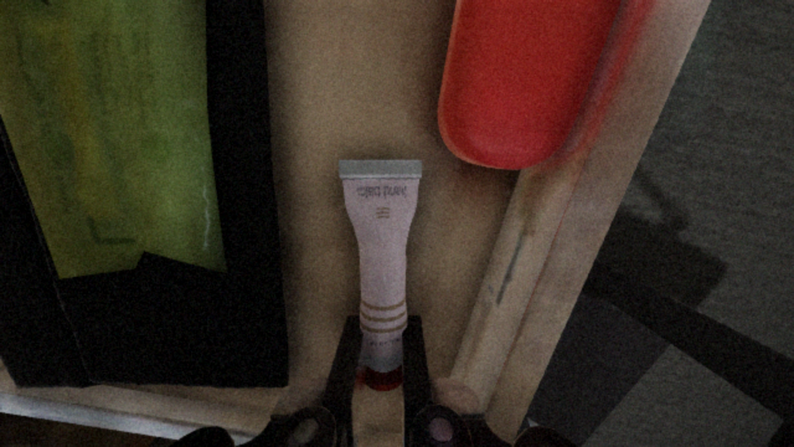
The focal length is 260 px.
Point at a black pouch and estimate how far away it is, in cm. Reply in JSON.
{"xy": [196, 329], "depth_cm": 9.4}
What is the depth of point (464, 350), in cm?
10.5
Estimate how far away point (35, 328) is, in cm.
9.1
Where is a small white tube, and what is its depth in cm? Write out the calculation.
Position in the image: (372, 190)
Opposite edges: (380, 160), (380, 372)
Size in pixels = 372 - 160 = 212 px
Physical size: about 6.8 cm
Distance = focal length * physical size / size in pixels = 260 * 6.8 / 212 = 8.3 cm
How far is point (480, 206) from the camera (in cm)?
9.5
